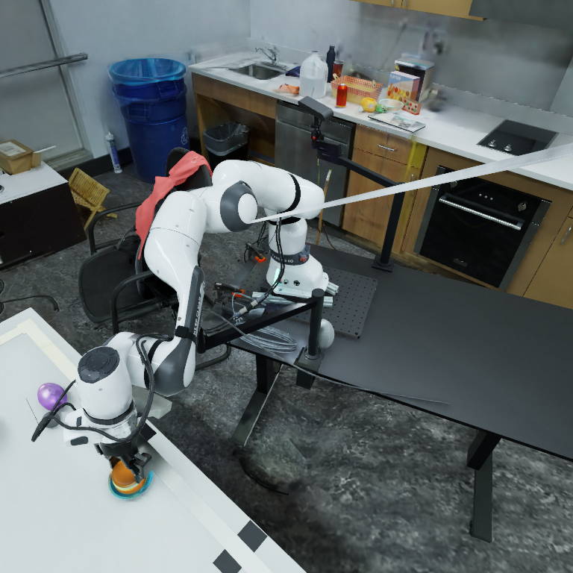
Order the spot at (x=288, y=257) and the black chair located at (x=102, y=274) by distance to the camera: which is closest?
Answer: spot at (x=288, y=257)
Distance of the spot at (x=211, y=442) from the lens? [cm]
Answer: 188
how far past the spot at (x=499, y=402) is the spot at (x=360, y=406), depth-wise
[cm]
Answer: 82
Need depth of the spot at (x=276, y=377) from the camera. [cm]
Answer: 205
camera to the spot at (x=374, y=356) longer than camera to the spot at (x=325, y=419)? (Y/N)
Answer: N.
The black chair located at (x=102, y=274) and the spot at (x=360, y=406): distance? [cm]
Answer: 138
